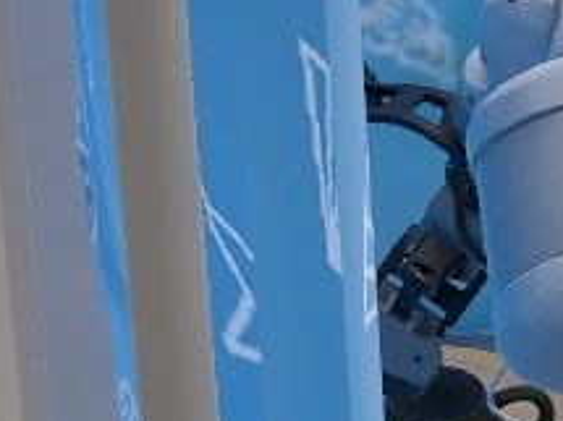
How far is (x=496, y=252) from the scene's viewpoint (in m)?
2.427

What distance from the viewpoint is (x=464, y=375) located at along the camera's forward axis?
10.377 ft

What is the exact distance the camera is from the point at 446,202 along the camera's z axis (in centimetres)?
302.3

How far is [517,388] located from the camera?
10.345 feet

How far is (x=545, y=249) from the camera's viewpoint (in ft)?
7.872

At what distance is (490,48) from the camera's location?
9.597ft
